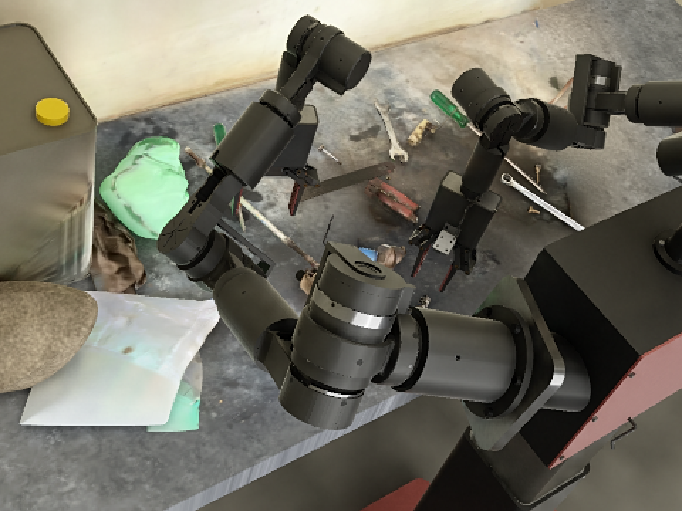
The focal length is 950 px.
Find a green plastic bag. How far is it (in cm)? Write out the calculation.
Location: (147, 179)
Edges: (120, 220), (178, 153)
Span in pixels = √((178 − 120)² + (220 − 153)²) = 89 px
Actual span ≈ 14.9 cm
Depth = focal length × actual span ÷ span in pixels = 950 × 14.9 ÷ 89 = 159.0 cm
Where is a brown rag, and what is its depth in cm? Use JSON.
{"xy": [112, 257], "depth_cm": 156.3}
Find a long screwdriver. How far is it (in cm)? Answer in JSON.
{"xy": [441, 101], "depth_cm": 201.7}
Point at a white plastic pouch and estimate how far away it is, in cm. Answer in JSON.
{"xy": [131, 338], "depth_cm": 146.9}
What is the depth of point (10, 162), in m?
1.26
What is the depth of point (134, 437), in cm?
139.6
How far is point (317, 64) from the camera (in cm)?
124.7
